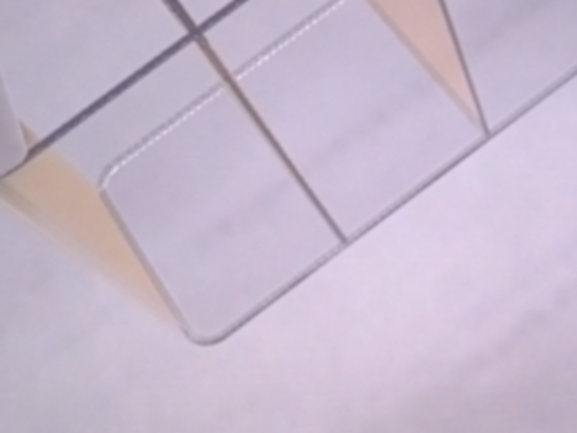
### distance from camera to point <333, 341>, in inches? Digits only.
10.9

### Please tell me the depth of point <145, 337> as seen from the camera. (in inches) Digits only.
11.5

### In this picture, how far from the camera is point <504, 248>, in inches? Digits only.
10.7

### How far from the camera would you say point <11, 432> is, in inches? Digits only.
11.6

